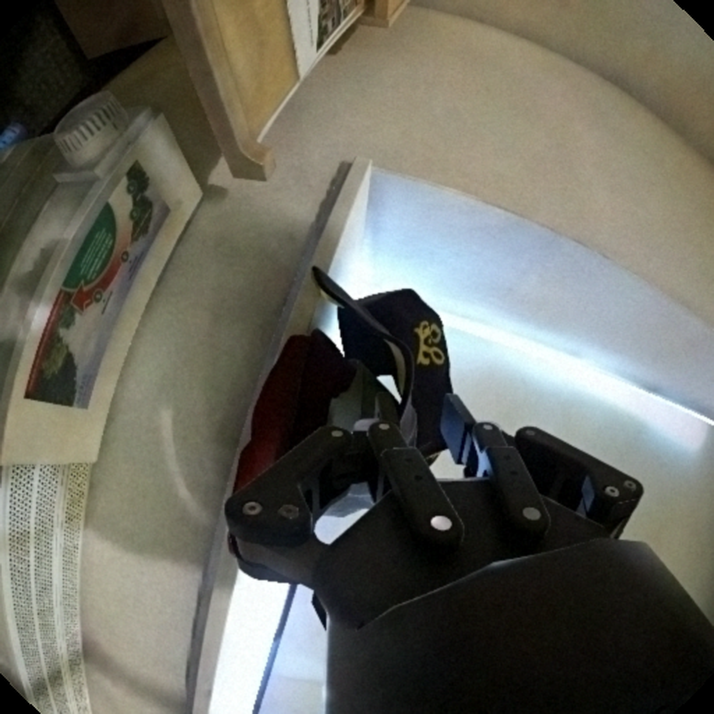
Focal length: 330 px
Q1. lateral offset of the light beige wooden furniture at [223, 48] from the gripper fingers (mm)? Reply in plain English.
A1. The left-right offset of the light beige wooden furniture at [223, 48] with respect to the end effector is 110 millimeters left.

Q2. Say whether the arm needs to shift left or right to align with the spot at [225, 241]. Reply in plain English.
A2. The spot at [225, 241] is positioned to the gripper's left.

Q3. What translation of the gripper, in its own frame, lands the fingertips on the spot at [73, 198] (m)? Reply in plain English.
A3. Measured from the fingertips in the gripper's frame, the spot at [73, 198] lies 0.254 meters left, 0.147 meters up and 0.038 meters forward.

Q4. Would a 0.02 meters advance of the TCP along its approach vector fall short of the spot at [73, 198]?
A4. yep

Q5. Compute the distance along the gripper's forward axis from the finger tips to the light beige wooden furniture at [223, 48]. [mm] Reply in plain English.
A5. The axial distance from the jaws to the light beige wooden furniture at [223, 48] is 11 millimeters.

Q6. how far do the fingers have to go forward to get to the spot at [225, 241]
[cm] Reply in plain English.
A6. In the gripper's forward direction, the gap from the tips to the spot at [225, 241] measures 16.7 centimeters.

